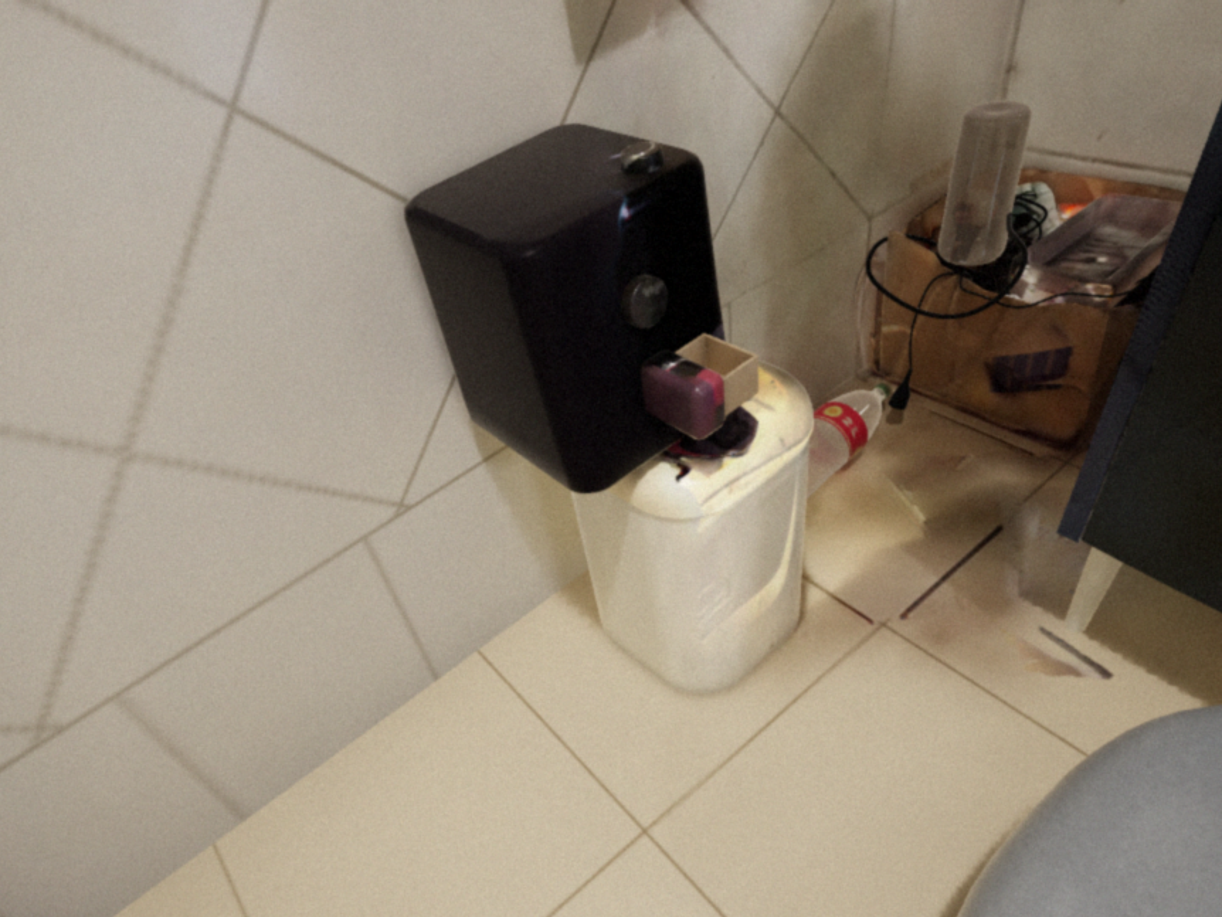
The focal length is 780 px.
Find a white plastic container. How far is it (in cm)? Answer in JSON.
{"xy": [669, 567], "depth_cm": 94.9}
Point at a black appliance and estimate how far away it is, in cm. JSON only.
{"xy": [621, 319], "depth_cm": 74.9}
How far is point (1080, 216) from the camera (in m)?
1.260
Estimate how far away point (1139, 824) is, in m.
0.658
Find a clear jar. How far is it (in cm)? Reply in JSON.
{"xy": [984, 192], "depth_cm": 124.0}
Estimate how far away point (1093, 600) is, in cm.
103.1
